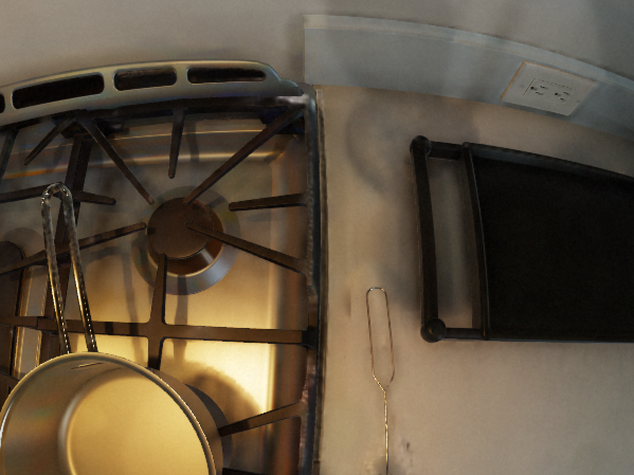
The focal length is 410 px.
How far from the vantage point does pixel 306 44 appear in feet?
1.424

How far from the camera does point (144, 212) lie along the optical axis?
458 mm

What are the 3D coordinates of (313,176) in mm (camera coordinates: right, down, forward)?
(-2, -60, 405)

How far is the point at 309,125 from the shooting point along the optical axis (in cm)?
42.4

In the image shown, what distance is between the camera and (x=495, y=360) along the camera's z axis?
398 mm

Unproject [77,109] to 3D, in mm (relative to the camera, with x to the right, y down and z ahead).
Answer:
(-278, -167, 425)

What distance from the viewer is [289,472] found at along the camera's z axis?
34.8 centimetres

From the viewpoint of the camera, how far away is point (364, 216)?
1.451 ft

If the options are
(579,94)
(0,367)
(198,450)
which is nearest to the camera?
(198,450)

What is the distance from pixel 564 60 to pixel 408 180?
26.8 centimetres

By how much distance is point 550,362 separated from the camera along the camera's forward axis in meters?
0.401

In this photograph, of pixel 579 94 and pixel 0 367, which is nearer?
pixel 0 367

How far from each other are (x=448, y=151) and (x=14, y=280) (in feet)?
1.742

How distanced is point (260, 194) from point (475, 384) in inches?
12.47

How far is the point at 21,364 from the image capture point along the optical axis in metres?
0.374

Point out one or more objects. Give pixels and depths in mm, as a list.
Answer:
- black tray (548, 256): 418 mm

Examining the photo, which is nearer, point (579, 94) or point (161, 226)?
point (161, 226)

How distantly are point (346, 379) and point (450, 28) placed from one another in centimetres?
40.7
